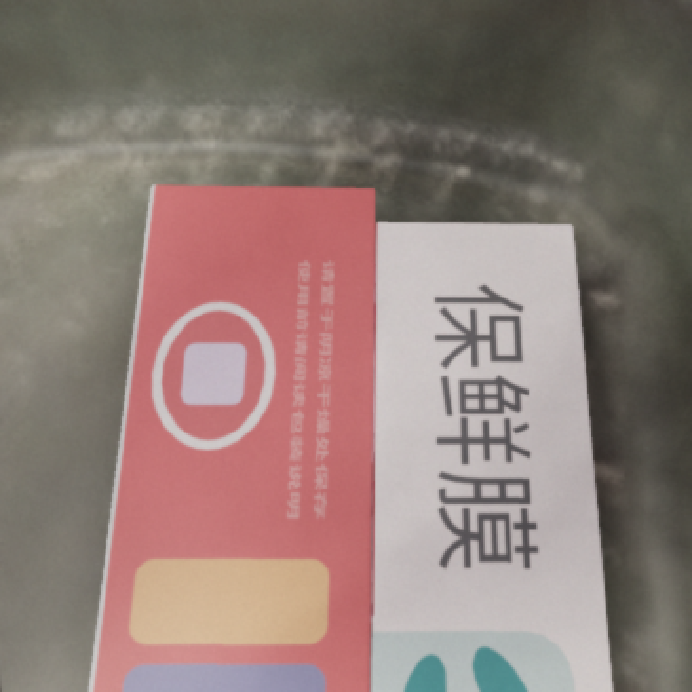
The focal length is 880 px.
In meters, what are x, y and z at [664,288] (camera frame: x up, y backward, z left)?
(0.016, -0.235, -0.087)

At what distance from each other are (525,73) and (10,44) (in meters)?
0.13

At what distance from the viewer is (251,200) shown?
0.21 m

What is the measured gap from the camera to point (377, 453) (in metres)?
0.19

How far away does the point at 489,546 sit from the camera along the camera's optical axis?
181mm

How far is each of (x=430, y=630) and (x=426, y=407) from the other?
46 millimetres

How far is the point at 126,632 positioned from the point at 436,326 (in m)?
0.09

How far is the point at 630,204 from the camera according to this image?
0.784ft

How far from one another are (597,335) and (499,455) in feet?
0.22

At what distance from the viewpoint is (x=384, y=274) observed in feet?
0.67

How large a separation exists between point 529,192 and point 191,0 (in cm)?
10.6

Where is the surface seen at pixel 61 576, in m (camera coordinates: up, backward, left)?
(-0.055, -0.220, 0.068)

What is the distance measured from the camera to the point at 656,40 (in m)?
0.20

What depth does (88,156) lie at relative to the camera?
0.26 metres

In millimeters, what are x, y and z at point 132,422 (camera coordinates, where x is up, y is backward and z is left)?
(-16, -194, 46)

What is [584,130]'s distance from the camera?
0.23m

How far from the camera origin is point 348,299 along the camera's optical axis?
20.2 centimetres
